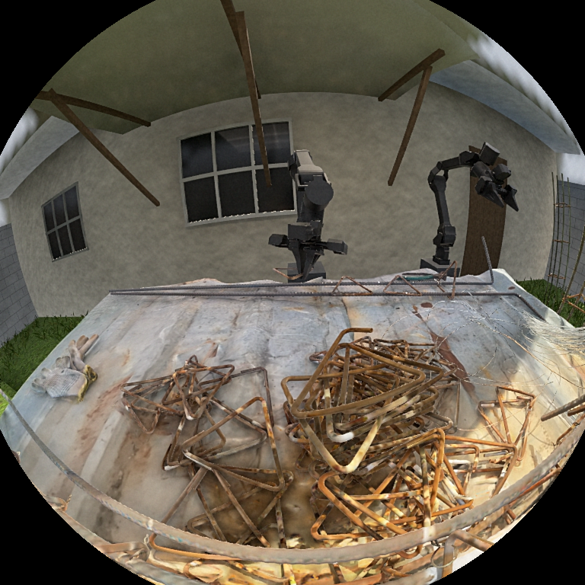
**Need the farther of the silver tie wire coil at pixel [538, 326] and the rusty triangular stirrup at pixel [350, 469] from the camera. Answer in a sentence.**
Between the silver tie wire coil at pixel [538, 326] and the rusty triangular stirrup at pixel [350, 469], the greater distance from the camera belongs to the silver tie wire coil.

**Say which is more distant from the camera: the spot at [357, 200] or the work glove at pixel [81, 346]. Answer in a sentence.**
Ranking the spot at [357, 200] and the work glove at pixel [81, 346] by depth, the farther comes out as the spot at [357, 200].

**Please estimate how far the rusty triangular stirrup at pixel [350, 469] lies from the work glove at pixel [81, 346]. Answer in a sentence.**
The distance separating the rusty triangular stirrup at pixel [350, 469] and the work glove at pixel [81, 346] is roughly 64.0 cm.

